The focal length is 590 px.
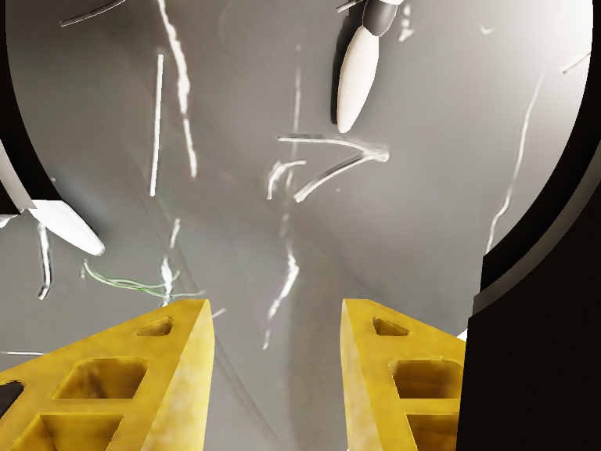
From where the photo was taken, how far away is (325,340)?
10.60 inches

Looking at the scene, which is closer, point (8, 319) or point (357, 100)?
point (357, 100)

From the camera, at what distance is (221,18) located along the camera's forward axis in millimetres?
183

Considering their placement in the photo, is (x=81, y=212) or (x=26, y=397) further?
(x=81, y=212)

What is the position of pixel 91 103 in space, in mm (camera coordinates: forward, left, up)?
(203, 72, 42)

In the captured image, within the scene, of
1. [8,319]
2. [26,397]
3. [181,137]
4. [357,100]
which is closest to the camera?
[26,397]

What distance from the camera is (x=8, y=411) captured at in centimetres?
7.5

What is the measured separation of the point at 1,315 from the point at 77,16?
15.3cm

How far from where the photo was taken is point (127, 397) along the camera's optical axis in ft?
0.31

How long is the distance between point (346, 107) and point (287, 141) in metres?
0.03

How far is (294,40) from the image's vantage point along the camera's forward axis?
0.610ft

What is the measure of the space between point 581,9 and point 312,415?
0.723 ft

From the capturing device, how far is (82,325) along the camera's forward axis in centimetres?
27.2

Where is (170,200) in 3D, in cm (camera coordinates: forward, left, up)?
(22.6, 5.0, 1.0)

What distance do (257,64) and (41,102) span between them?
0.254ft

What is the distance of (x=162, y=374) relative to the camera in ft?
0.27

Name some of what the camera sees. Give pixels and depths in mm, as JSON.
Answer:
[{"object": "slim beige stick", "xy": [352, 96], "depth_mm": 188}]

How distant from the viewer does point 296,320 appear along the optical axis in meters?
0.26
